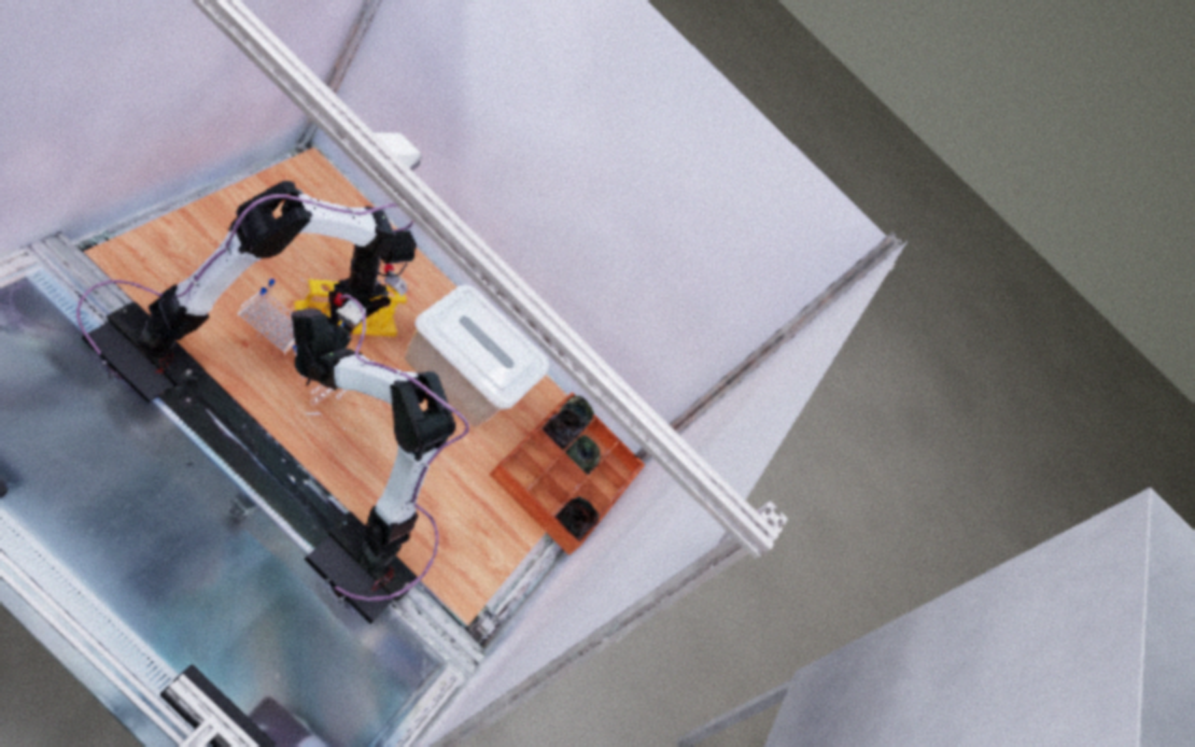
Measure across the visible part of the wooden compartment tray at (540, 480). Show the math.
Physical size ≈ 26.8 cm
Edges: (530, 433), (608, 511)
Size in the image = √((608 - 530)² + (511 - 433)²) = 110 px
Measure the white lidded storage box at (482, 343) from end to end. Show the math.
Physical size ≈ 29.2 cm
Edges: (440, 300), (529, 390)
Size in the image = √((529 - 440)² + (390 - 300)²) = 127 px
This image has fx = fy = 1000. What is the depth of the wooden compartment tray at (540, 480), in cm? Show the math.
Depth = focal length · physical size / size in the image = 1000 · 26.8 / 110 = 243.6 cm
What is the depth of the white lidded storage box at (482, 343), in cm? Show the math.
Depth = focal length · physical size / size in the image = 1000 · 29.2 / 127 = 229.9 cm
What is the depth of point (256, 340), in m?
2.16
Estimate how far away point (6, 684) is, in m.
2.22
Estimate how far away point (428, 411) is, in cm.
177.7
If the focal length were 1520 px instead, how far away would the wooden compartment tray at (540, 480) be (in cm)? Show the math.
Depth = focal length · physical size / size in the image = 1520 · 26.8 / 110 = 370.3 cm
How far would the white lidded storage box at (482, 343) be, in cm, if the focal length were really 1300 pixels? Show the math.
Depth = focal length · physical size / size in the image = 1300 · 29.2 / 127 = 298.9 cm
